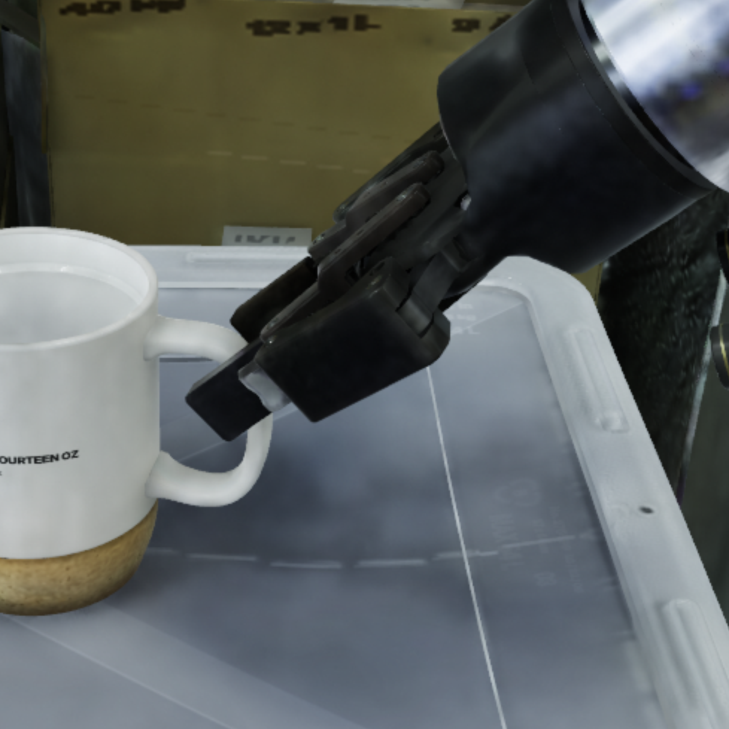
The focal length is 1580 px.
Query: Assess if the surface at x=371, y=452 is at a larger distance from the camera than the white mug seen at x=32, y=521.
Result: Yes
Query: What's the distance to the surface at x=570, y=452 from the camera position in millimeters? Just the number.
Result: 659
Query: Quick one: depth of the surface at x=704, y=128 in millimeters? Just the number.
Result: 416
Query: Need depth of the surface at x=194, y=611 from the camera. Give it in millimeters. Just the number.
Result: 570
